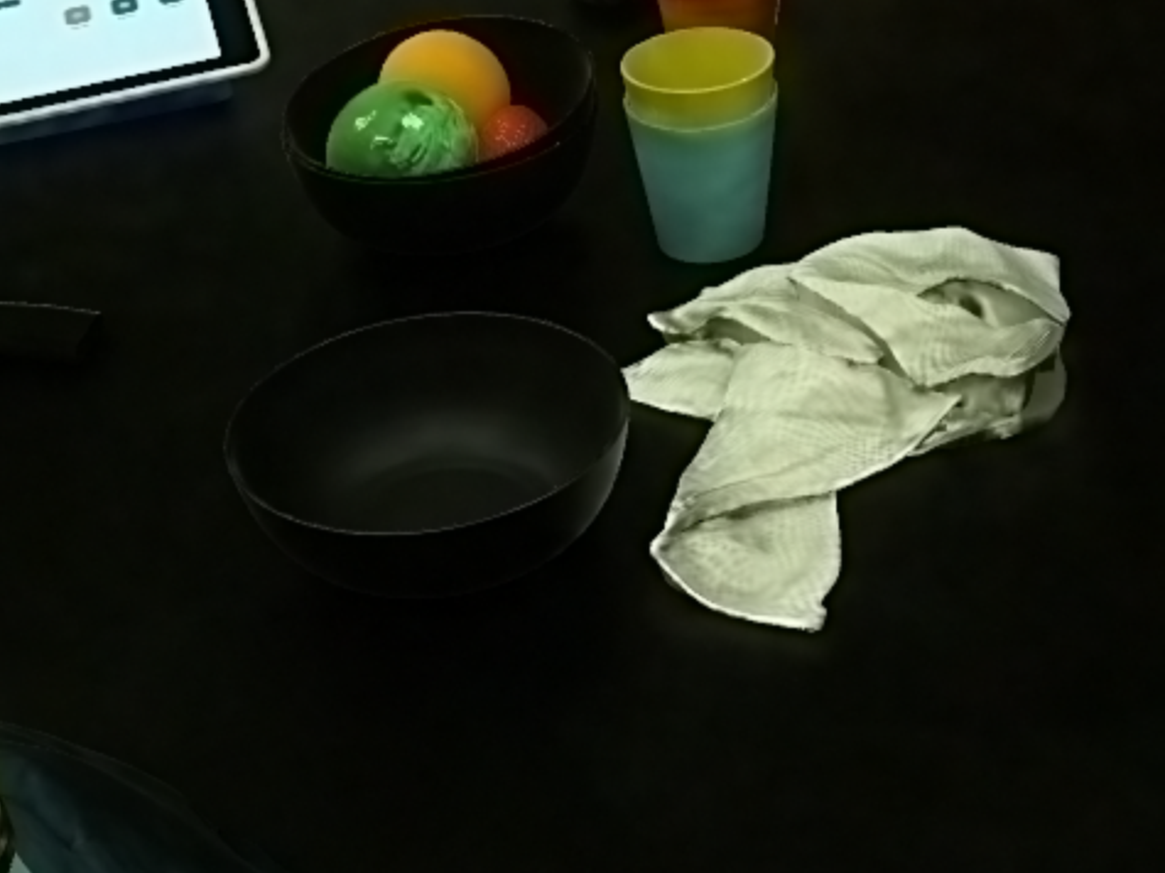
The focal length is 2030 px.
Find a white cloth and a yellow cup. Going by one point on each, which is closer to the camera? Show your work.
White cloth: at (798, 351), depth ≈ 92.7 cm
Yellow cup: at (690, 77), depth ≈ 107.0 cm
Compare the depths: 92.7 < 107.0
Closer to the camera: white cloth
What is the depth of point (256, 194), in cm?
120.3
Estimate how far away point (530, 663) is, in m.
0.81
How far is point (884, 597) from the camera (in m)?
0.82
